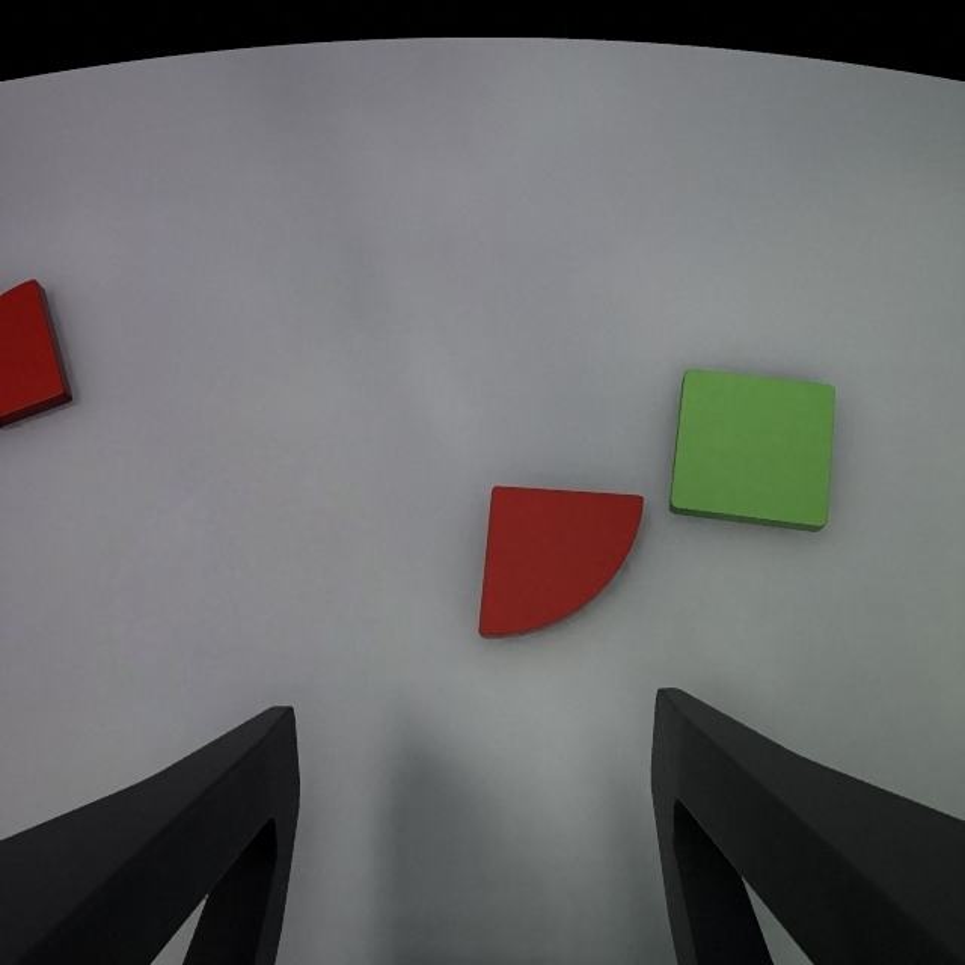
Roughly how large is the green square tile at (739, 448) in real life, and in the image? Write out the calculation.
Real size: about 2.5 cm
Edges: (675, 441), (830, 459)
Size in pixels = sqrt((830 - 675)^2 + (459 - 441)^2) = 156 px
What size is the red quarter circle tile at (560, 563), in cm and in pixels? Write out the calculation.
Real size: about 2.2 cm
Edges: (556, 625), (566, 490)
Size in pixels = sqrt((566 - 556)^2 + (625 - 490)^2) = 135 px
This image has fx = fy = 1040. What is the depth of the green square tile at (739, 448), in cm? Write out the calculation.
Distance = focal length * real size / size in pixels = 1040 * 2.5 / 156 = 16.7 cm
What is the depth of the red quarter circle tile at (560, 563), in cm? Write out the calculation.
Distance = focal length * real size / size in pixels = 1040 * 2.2 / 135 = 16.9 cm
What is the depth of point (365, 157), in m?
0.199
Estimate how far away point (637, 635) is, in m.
0.167
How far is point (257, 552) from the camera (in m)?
0.176
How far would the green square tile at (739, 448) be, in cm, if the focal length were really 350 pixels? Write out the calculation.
Distance = focal length * real size / size in pixels = 350 * 2.5 / 156 = 5.6 cm
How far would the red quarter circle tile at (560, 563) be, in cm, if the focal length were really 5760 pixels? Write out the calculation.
Distance = focal length * real size / size in pixels = 5760 * 2.2 / 135 = 93.9 cm
